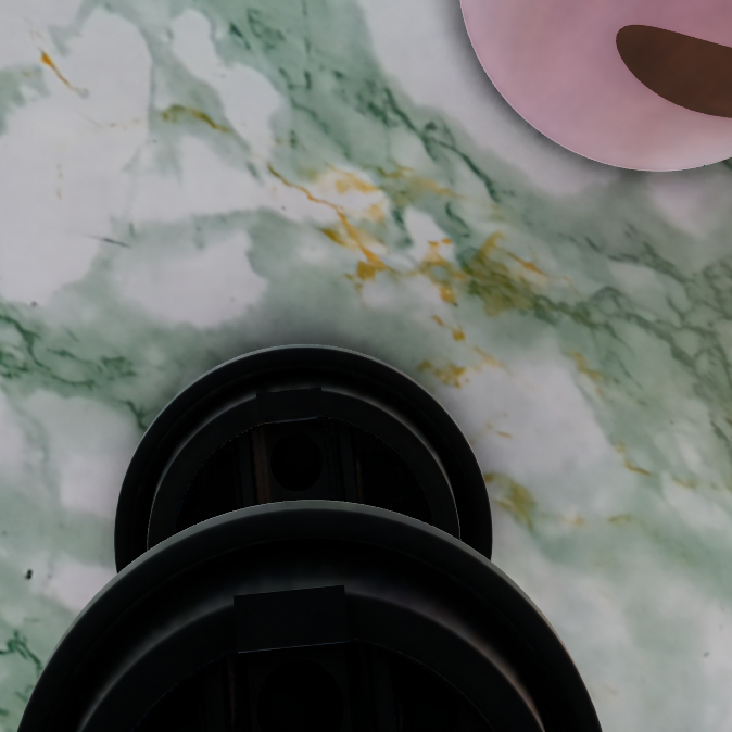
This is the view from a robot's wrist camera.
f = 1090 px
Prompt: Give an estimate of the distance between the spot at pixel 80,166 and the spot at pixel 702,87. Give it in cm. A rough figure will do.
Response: Just about 16 centimetres.

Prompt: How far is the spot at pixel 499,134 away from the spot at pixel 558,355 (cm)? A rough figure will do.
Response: It comes to 6 centimetres.

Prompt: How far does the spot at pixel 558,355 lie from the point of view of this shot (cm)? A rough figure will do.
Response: 30 centimetres from the camera.

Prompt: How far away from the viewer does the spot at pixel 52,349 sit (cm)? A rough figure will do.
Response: 29 centimetres, roughly.

